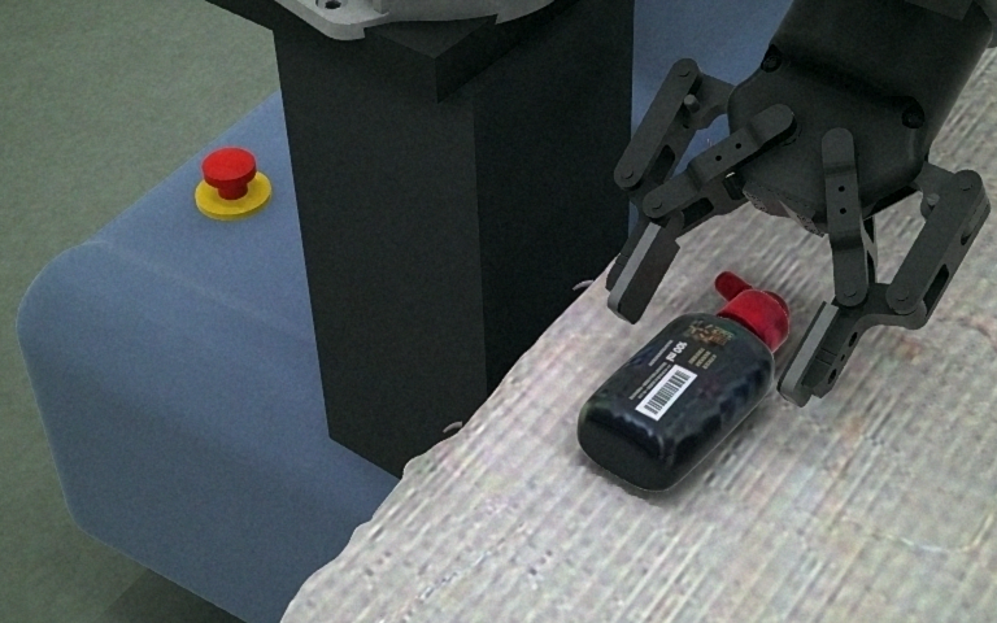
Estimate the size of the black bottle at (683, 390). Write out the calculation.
Actual size: about 8.1 cm
Opposite edges: (605, 469), (746, 328)
Size in the image = sqrt((746 - 605)^2 + (469 - 328)^2) = 199 px
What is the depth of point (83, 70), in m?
2.15
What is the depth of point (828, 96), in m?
0.67
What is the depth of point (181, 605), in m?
1.52
